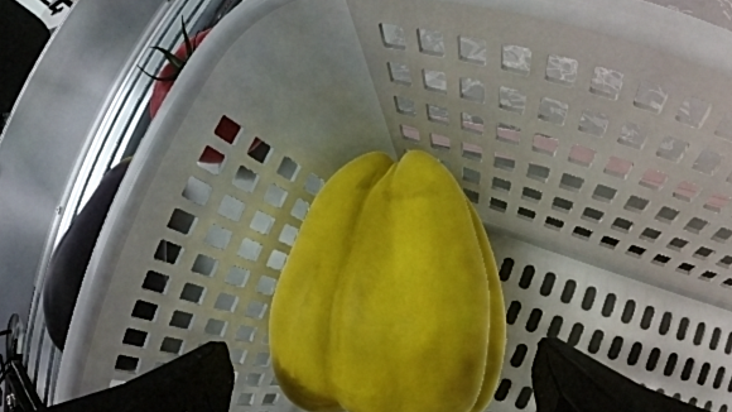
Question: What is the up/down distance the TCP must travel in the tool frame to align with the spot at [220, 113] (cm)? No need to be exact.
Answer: Target offset 6 centimeters up.

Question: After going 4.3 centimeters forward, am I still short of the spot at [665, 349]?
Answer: no

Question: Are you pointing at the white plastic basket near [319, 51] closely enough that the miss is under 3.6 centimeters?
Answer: no

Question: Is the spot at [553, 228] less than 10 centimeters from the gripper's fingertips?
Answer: yes

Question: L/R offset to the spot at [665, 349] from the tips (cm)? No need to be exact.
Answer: My estimate is 12 centimeters to the right.

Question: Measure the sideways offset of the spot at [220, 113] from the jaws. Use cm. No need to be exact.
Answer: For the spot at [220, 113]: 5 centimeters to the left.

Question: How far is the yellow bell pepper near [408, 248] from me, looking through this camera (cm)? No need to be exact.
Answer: 9 centimeters or so.

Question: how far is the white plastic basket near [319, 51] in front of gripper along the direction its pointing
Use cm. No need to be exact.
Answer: 5 centimeters in the pointing direction.

